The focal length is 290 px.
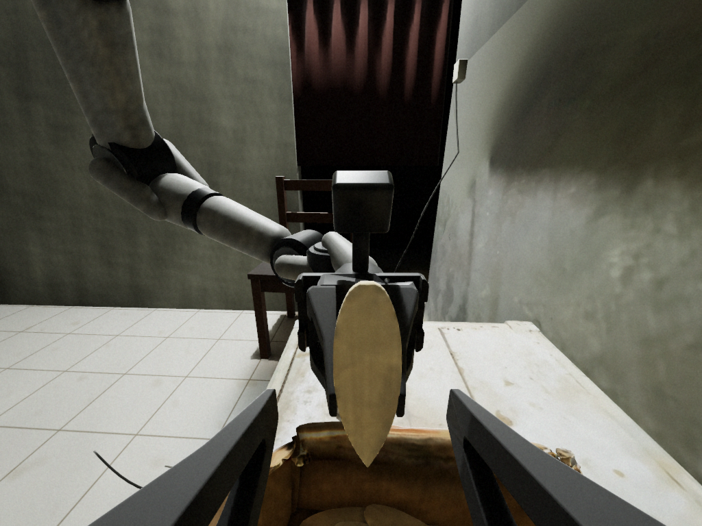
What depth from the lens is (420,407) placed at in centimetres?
43.2

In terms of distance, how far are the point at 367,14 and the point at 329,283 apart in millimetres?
1728

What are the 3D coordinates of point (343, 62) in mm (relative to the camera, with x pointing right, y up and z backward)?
(-41, 1041, -1485)

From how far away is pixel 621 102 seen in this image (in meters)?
0.472

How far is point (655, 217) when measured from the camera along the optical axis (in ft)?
1.342

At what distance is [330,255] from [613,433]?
1.505 feet

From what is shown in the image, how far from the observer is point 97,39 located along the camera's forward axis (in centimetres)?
28.4

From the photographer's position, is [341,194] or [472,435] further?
[341,194]

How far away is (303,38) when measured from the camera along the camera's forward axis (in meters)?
1.470

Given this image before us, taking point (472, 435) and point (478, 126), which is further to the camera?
point (478, 126)

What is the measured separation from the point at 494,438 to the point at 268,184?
1.773 meters

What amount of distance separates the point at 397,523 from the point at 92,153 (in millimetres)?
574

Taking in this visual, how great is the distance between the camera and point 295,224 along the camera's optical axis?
1.757 m

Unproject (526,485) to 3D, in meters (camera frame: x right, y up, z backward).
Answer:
(0.036, -0.045, -0.058)

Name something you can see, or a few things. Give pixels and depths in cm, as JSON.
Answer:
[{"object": "dark wooden chair", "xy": [260, 277], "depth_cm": 131.9}]

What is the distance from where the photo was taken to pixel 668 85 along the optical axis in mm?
398

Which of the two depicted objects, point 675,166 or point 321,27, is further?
point 321,27

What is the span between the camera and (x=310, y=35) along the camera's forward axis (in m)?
1.443
